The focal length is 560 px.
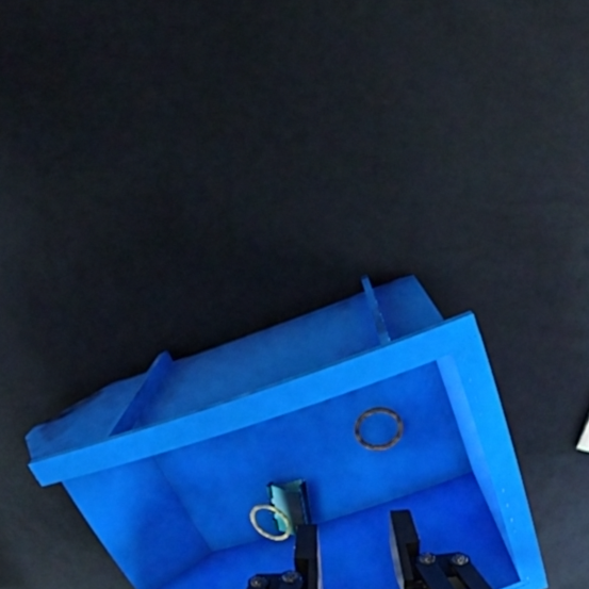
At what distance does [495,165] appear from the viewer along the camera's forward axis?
8.11 inches

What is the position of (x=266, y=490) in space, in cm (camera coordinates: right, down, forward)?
(-1.3, 8.9, 24.6)

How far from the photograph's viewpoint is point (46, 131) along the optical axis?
0.687ft

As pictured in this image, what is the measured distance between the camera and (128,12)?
0.195 meters

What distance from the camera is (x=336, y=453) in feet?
0.783

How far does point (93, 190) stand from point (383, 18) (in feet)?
0.433

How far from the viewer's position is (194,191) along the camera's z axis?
0.702 ft

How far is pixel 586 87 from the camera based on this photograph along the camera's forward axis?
0.195 m

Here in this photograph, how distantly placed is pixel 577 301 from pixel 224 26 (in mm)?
183

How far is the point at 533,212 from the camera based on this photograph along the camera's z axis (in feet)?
0.690

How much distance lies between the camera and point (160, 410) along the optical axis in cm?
18.4

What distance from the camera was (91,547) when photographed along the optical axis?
26.6cm

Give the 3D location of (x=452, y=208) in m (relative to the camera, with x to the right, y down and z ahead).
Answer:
(0.061, -0.033, 0.212)

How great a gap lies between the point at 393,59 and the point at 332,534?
0.661 feet

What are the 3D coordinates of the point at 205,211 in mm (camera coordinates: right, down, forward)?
(-35, -32, 216)
